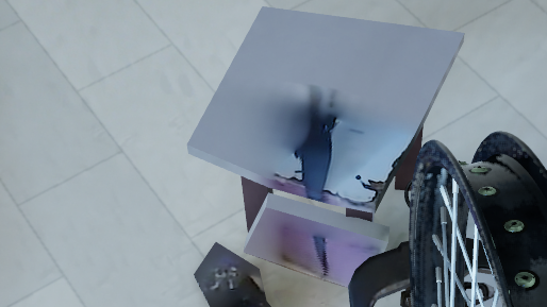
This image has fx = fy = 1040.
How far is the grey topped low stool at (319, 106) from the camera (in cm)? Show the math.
Real span ≈ 28.4 cm
Edge pixels: (263, 259), (353, 18)
Apparent span = √((353 − 263)² + (259 − 18)²) = 257 px
Depth = focal length × real span / apparent span = 1040 × 28.4 / 257 = 114.9 cm
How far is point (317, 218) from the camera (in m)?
1.10
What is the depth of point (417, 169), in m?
0.60
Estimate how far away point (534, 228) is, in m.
0.44
